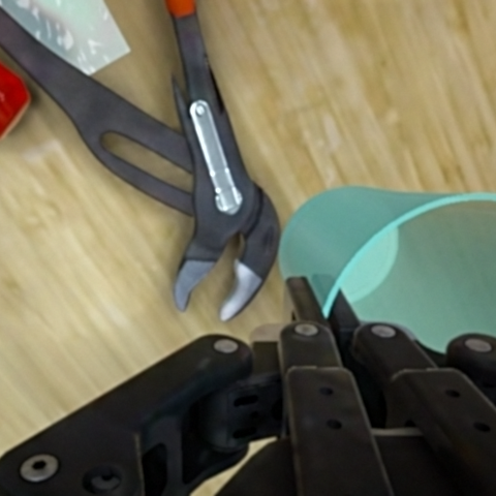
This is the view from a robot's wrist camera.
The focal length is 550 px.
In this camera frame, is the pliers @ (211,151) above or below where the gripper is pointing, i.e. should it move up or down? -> Up.
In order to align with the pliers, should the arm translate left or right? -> Left.
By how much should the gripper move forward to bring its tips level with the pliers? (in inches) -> 1.7 inches.
